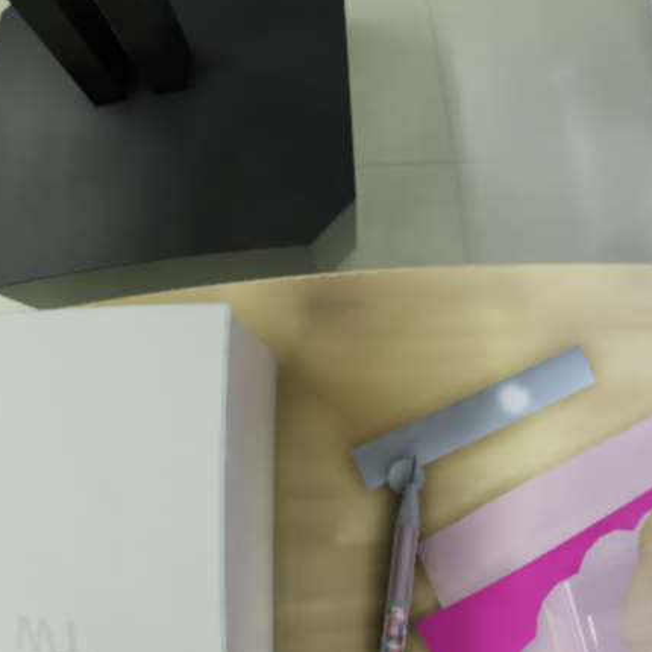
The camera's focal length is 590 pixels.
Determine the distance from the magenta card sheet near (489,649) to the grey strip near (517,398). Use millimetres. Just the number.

116

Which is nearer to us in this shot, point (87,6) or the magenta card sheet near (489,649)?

magenta card sheet near (489,649)

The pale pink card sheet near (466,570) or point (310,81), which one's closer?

pale pink card sheet near (466,570)

